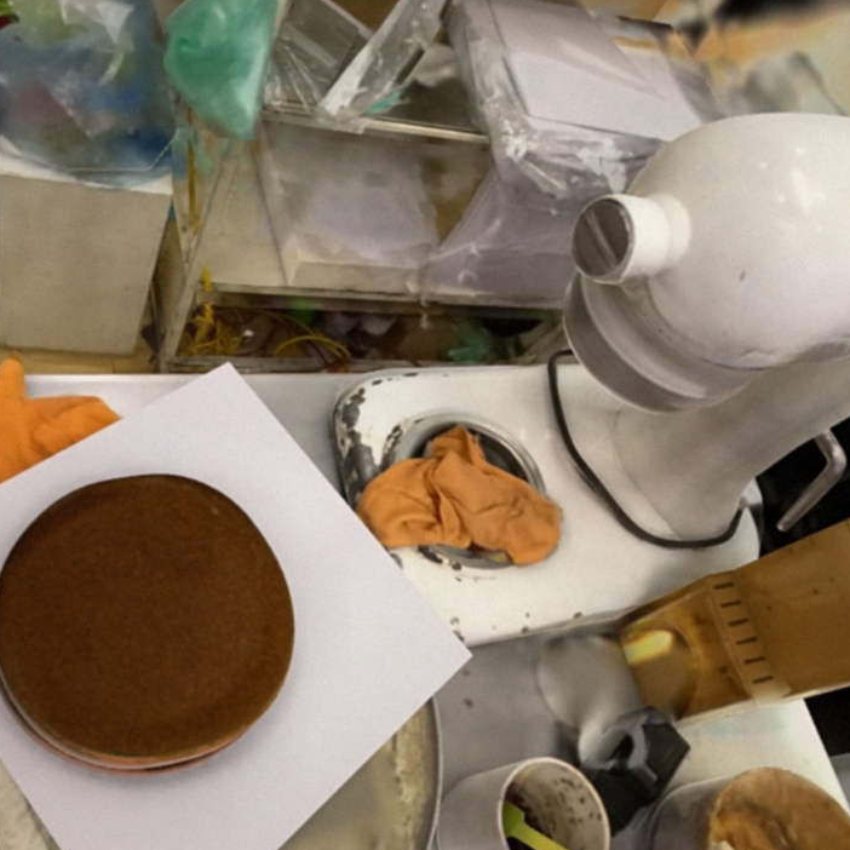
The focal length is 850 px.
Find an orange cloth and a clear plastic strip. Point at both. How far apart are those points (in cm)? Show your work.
Orange cloth: at (447, 478), depth ≈ 67.4 cm
Clear plastic strip: at (392, 45), depth ≈ 104.5 cm
Difference across the image ≈ 50.9 cm
Depth difference = 104.5 - 67.4 = 37.1 cm
Distance = √(difference across the image² + depth difference²) = √(50.9² + 37.1²) = 63.0 cm
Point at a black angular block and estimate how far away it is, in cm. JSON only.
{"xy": [618, 757], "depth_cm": 61.8}
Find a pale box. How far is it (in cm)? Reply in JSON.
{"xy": [74, 230], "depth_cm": 129.6}
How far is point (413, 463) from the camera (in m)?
0.678
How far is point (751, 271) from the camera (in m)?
0.383
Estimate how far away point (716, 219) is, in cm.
38.5
